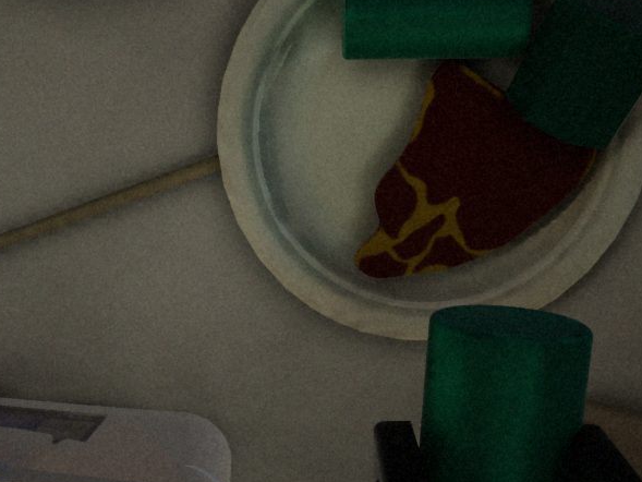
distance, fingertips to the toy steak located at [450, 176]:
16.2 cm.
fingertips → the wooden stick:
19.9 cm.
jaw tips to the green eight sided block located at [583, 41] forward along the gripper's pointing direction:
12.4 cm.
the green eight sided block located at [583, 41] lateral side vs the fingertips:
Right.
